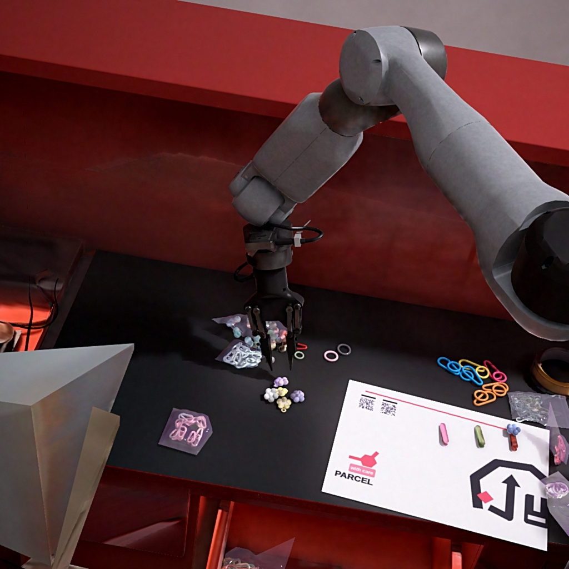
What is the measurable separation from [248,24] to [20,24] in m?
0.350

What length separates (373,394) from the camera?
1.592m

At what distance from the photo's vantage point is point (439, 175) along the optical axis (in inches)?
41.54

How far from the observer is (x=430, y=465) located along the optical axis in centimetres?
149.2

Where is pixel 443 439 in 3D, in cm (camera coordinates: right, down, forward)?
(24.7, 24.1, 152.4)

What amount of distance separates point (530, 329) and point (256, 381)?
2.209 ft

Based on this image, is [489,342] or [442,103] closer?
[442,103]

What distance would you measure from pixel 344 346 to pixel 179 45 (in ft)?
1.871

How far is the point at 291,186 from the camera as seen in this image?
136.1cm

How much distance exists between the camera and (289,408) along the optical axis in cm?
155.0

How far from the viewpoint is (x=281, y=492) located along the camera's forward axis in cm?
142.2

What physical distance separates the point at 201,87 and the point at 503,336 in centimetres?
72.3

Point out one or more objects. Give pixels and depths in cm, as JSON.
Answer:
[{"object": "white printed sheet", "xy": [374, 435], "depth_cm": 152.5}, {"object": "beige panel", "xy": [75, 519], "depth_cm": 132.6}]

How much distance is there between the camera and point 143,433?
1474 millimetres

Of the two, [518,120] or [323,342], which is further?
[323,342]

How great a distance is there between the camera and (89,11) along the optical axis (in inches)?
59.94

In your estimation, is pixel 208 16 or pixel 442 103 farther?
pixel 208 16

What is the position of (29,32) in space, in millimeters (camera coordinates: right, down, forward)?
(-376, -372, 1447)
